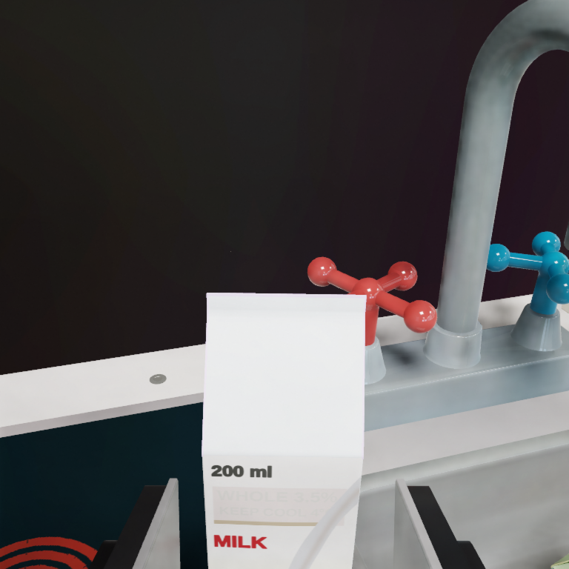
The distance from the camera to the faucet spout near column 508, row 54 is 20.5cm.
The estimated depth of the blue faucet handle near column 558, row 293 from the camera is 24.5cm.
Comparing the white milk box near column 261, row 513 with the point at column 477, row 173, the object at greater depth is the point at column 477, row 173.
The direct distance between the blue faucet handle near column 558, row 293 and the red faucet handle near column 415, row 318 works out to 6.3cm.
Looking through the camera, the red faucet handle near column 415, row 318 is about 22.9cm away.
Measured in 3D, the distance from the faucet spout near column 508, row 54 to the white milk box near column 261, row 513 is 16.3cm.
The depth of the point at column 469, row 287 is 25.2cm.
